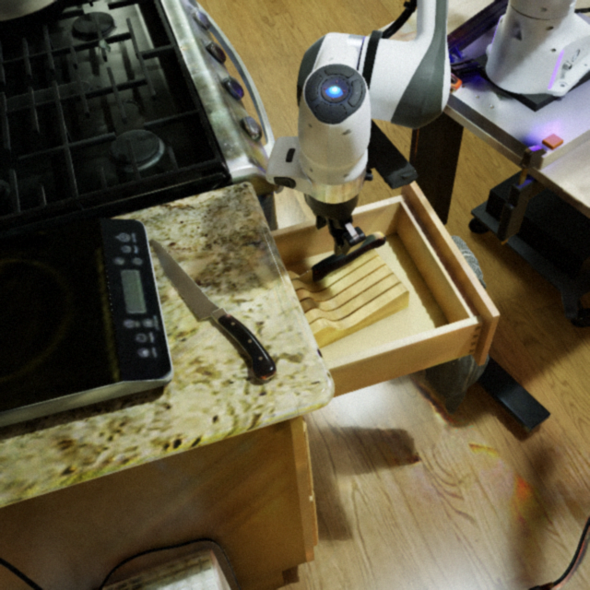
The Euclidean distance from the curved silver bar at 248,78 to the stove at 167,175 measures 0.42 metres.
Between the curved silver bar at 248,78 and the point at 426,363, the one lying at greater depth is the curved silver bar at 248,78.
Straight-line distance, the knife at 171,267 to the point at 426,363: 0.43 metres.
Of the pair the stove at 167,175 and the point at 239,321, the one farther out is the stove at 167,175.
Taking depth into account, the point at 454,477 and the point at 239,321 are 1.06 metres apart.
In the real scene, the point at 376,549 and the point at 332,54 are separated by 1.26 metres, point to point.
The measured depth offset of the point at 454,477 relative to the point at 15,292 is 0.84 metres.
